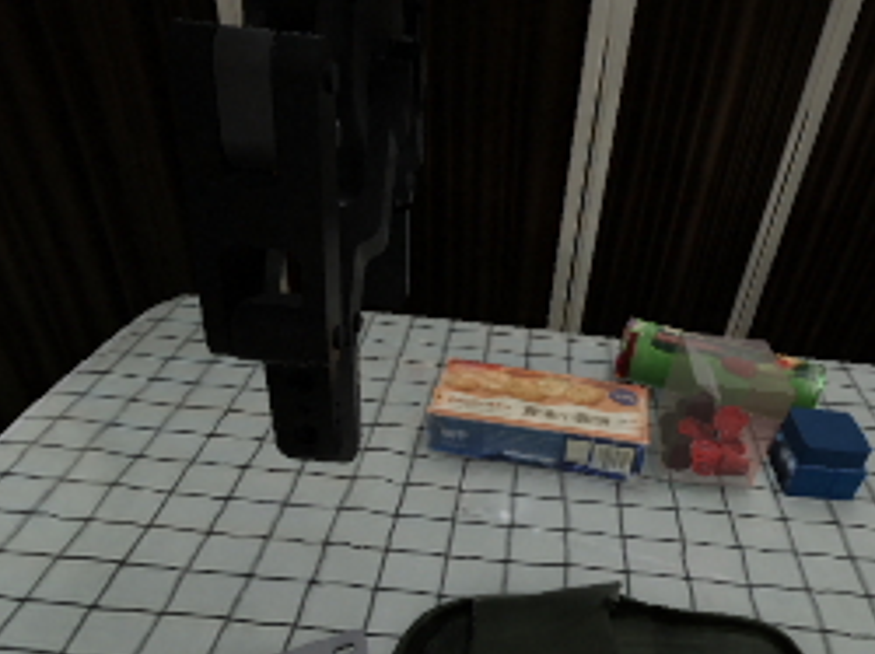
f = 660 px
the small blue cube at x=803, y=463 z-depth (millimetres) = 566
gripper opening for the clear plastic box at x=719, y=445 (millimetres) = 111
